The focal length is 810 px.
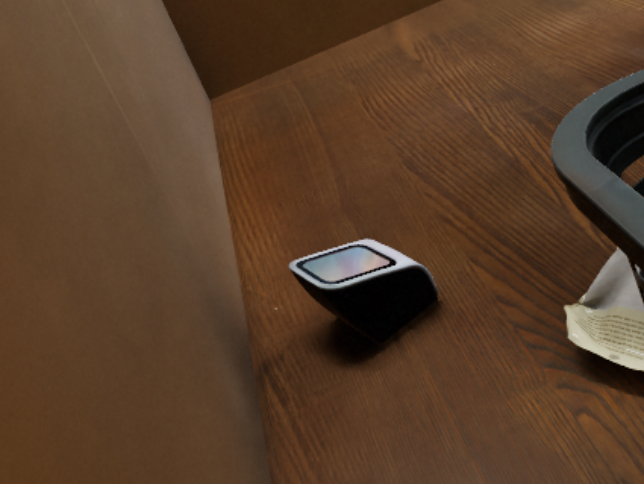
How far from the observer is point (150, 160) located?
0.764 meters

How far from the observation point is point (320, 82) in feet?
4.833

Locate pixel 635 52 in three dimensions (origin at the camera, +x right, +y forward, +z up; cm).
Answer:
(44.1, 111.7, 26.6)

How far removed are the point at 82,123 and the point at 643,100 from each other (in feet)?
1.214

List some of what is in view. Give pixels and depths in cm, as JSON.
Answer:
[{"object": "white black scanner", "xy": [350, 284], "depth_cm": 74.7}]

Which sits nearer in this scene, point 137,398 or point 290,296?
point 137,398

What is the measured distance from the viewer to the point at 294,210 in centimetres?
110.0

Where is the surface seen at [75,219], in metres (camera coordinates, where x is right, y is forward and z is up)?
(-0.140, 0.478, 0.012)

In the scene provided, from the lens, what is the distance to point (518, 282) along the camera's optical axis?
0.792 meters

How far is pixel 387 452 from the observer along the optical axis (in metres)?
0.672

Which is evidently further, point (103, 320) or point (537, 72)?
point (537, 72)

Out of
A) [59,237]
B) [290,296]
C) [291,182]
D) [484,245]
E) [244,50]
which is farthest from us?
[244,50]

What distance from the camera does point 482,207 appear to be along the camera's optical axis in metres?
0.933

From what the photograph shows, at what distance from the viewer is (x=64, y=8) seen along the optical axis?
0.676m

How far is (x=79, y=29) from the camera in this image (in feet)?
2.290

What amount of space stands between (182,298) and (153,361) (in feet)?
0.490

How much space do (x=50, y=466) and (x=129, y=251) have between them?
254 millimetres

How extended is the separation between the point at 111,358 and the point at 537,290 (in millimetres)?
461
